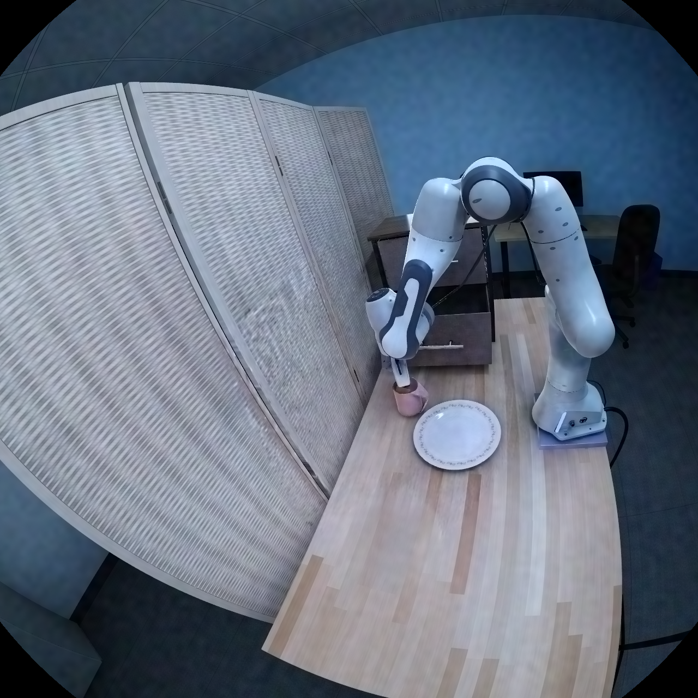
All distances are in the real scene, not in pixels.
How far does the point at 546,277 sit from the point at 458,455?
1.661 feet

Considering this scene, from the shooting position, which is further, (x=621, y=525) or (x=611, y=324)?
(x=621, y=525)

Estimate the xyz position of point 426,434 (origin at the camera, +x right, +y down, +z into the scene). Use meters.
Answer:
(0.224, 0.250, 0.845)

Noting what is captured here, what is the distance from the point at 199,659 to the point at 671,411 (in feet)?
10.13

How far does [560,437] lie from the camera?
0.64m

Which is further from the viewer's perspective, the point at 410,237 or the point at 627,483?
the point at 627,483

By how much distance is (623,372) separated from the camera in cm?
155.6

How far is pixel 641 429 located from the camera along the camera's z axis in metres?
1.18

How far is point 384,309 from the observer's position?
2.520ft

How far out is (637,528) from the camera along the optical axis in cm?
80.6

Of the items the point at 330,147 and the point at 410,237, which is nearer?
the point at 410,237

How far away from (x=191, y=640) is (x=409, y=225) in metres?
2.27

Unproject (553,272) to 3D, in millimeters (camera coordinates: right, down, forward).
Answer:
(384, -144, 471)

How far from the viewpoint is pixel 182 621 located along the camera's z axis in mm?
1028

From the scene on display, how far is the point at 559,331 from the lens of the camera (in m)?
0.59

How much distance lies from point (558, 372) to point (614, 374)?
1696 mm

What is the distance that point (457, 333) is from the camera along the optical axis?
926 millimetres
